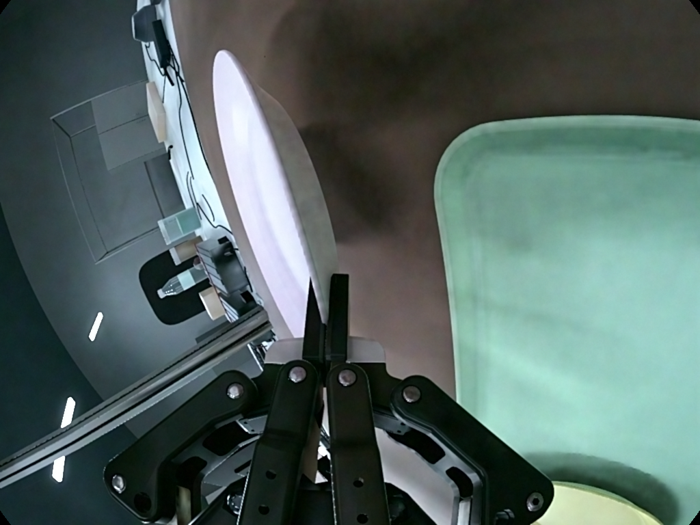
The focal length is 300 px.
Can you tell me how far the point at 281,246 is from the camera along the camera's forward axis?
0.22m

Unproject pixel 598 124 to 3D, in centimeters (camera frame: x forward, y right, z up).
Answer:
(6.1, 7.6, 4.2)

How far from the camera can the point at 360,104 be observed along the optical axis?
0.15 meters

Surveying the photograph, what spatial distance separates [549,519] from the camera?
6.08 inches

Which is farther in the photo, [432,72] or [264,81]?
[264,81]

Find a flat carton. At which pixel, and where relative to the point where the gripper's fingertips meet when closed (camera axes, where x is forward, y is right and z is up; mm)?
(156,108), offset (556, -577, 479)

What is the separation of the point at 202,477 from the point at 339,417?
0.06 metres

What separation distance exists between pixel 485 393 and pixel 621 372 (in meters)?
0.10

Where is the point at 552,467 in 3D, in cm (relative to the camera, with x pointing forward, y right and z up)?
(14.2, 14.8, -14.9)

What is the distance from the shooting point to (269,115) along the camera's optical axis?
8.1cm

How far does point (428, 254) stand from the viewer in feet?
0.55

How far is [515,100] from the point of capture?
0.09m

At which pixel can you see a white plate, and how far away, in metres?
(279, 165), 0.076 metres

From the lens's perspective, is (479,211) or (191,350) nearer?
(479,211)

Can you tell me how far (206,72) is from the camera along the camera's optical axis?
0.31 metres

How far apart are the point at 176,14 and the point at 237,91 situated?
44.8 cm

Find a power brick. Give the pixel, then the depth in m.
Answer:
(156, 29), 0.416 m

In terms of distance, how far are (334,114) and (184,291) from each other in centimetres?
185.4

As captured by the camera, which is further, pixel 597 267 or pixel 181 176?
pixel 181 176

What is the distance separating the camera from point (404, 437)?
84 millimetres

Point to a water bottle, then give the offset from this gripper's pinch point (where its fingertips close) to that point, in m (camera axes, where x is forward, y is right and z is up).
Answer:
(177, 287), offset (0.784, -0.591, -0.074)
